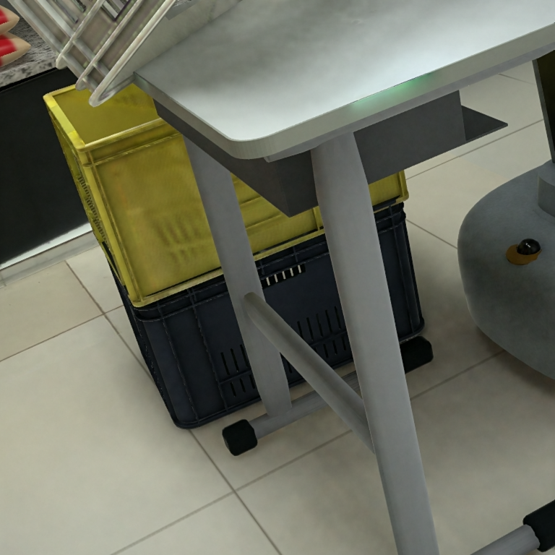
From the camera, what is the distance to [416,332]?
6.231 feet

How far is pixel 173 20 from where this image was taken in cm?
124.3

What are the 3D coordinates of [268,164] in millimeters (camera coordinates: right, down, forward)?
(-10, -121, 997)

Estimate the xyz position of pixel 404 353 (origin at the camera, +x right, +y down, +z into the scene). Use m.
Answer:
(0.243, 0.145, 1.784)

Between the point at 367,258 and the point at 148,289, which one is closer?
the point at 367,258

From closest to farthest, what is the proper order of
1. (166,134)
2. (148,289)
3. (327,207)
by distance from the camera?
(327,207) < (166,134) < (148,289)

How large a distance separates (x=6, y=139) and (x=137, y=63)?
4.479 ft

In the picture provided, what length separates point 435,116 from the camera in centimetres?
103.5

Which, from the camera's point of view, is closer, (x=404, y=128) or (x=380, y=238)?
(x=404, y=128)

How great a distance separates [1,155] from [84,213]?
0.967 feet

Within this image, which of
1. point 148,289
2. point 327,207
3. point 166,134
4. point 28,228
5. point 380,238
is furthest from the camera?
point 28,228

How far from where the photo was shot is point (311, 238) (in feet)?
5.678

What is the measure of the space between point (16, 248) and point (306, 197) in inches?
67.30

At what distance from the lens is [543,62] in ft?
5.026

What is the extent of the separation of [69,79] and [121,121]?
68.1 cm

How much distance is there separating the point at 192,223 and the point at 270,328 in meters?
0.265

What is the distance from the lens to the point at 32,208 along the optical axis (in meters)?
2.531

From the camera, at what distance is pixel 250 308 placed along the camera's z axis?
1.557m

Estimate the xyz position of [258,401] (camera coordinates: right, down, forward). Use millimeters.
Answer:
(-38, 244, 1830)

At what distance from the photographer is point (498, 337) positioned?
5.569 ft

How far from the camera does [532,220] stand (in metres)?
1.670

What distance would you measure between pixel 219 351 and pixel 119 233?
0.321 m

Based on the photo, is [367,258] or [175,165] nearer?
[367,258]
